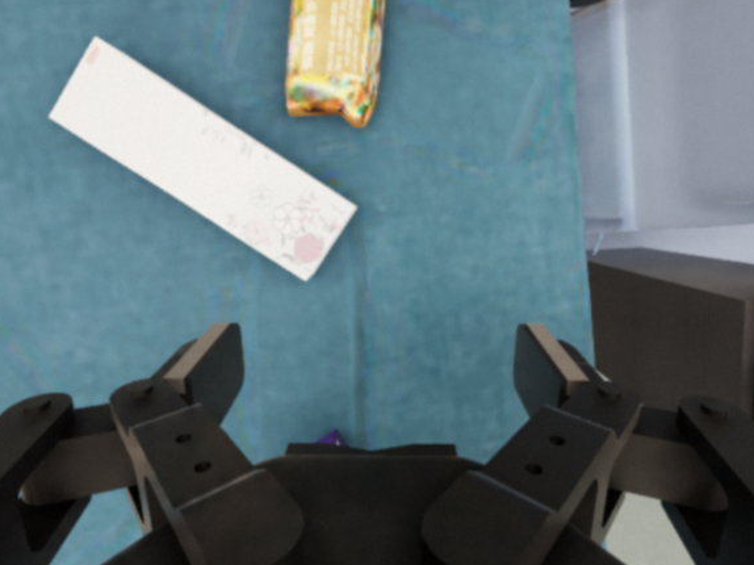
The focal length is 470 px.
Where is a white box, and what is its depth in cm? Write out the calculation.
Pixel: (254, 184)
Edge pixels: (72, 76), (333, 243)
Size in the image = sqrt((333 - 72)^2 + (243 - 76)^2) = 310 px
Real size ≈ 19.2 cm
Depth = focal length * real size / size in the image = 470 * 19.2 / 310 = 29.1 cm
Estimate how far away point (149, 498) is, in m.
0.08
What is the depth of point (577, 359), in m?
0.13
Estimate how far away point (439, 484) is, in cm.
7.6
